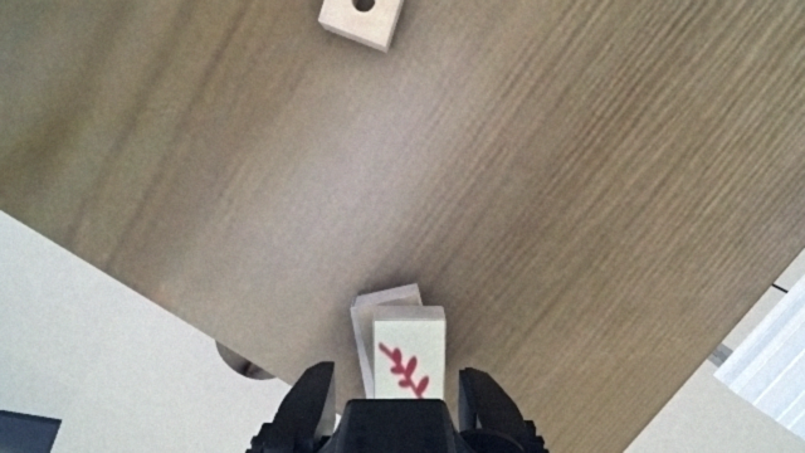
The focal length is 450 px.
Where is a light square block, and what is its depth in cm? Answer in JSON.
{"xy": [357, 28], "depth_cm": 18.7}
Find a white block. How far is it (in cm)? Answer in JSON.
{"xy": [401, 373], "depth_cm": 18.7}
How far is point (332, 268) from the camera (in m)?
0.225
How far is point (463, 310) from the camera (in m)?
0.230
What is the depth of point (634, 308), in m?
0.229
